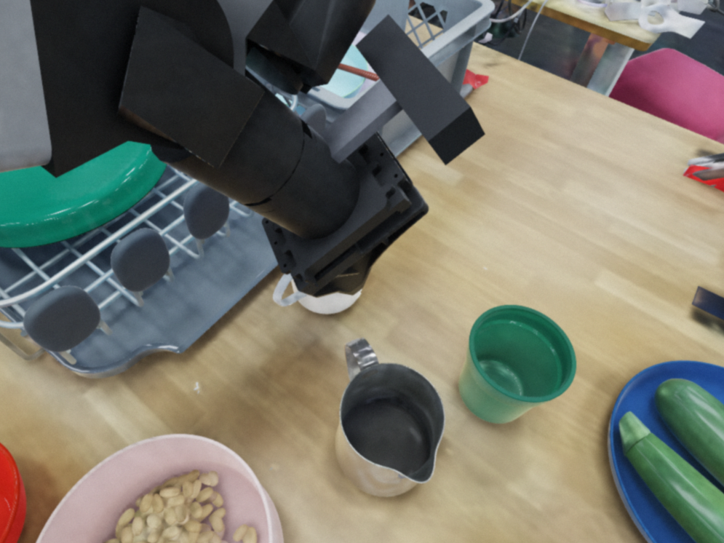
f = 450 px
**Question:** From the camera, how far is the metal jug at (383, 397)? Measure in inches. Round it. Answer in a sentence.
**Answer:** The metal jug at (383, 397) appears at a camera distance of 15 inches.

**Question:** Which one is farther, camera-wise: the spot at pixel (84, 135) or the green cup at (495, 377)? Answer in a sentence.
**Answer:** As for the spot at pixel (84, 135) and the green cup at (495, 377), the farther away is the green cup at (495, 377).

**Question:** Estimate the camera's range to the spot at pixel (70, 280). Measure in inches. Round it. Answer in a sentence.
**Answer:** In camera coordinates, the spot at pixel (70, 280) has a depth of 16 inches.

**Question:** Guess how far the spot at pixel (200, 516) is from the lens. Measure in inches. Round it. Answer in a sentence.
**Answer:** The camera depth at the spot at pixel (200, 516) is 12 inches.

